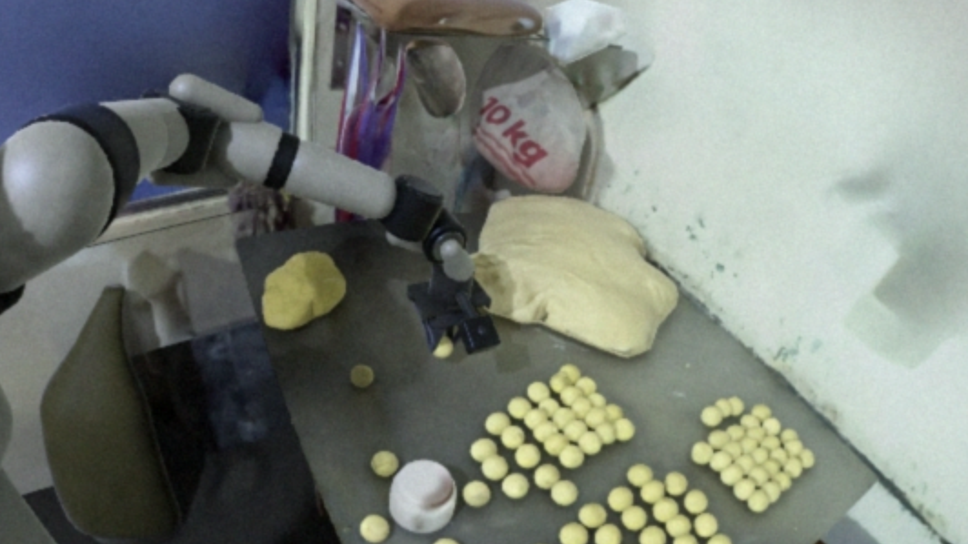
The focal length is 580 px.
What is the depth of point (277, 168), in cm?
57.0
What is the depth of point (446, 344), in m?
0.822
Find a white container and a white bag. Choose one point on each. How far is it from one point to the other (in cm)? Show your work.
White container: pixel (419, 492), depth: about 61.4 cm
White bag: pixel (535, 106), depth: about 118.4 cm
Offset in the image plane: about 63.0 cm
Depth offset = 118.4 - 61.4 = 57.0 cm
Straight-line distance = sqrt(offset in the image plane^2 + depth offset^2) = sqrt(63.0^2 + 57.0^2) = 85.0 cm
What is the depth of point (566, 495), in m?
0.680
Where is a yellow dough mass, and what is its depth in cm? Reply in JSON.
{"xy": [319, 284], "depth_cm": 91.1}
